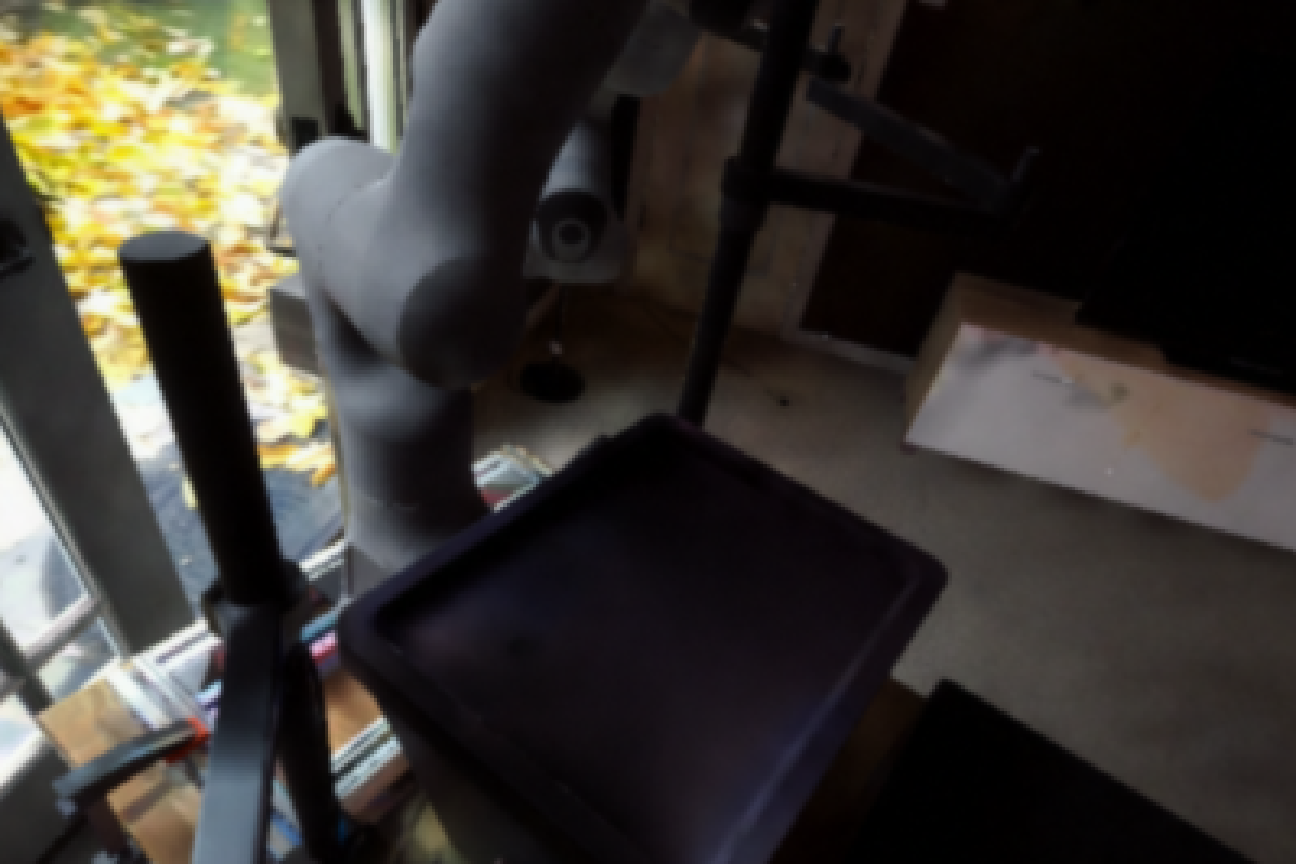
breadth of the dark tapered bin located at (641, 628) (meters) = 0.279
